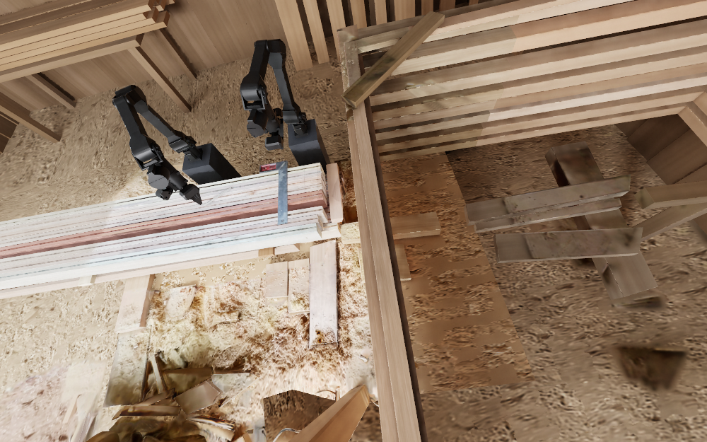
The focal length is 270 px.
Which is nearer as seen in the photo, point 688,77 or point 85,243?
point 688,77

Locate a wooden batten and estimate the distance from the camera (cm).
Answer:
(400, 54), 71.6 cm

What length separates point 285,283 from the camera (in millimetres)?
1185

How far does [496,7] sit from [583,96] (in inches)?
22.93

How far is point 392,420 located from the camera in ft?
1.35

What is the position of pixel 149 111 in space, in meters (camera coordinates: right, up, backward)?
(-0.789, 0.423, -1.040)

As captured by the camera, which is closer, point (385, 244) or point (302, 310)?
point (385, 244)

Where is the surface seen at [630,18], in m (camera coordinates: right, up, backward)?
(0.821, 0.600, -0.799)

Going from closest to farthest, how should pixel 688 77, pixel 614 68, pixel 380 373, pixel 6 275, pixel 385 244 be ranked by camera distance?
pixel 380 373 < pixel 385 244 < pixel 614 68 < pixel 688 77 < pixel 6 275

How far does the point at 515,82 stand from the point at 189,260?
1.48 metres

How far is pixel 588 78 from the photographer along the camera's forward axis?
929 millimetres

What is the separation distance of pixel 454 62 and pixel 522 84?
266mm

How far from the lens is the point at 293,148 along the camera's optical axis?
1.29 metres

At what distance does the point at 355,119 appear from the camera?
664 mm

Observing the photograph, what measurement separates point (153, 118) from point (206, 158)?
28.1 centimetres

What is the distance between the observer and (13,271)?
1.19 m

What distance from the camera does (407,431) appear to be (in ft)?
1.28

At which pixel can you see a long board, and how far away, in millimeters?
[327, 254], 1210 millimeters

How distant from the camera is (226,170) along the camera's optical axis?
146.0 cm
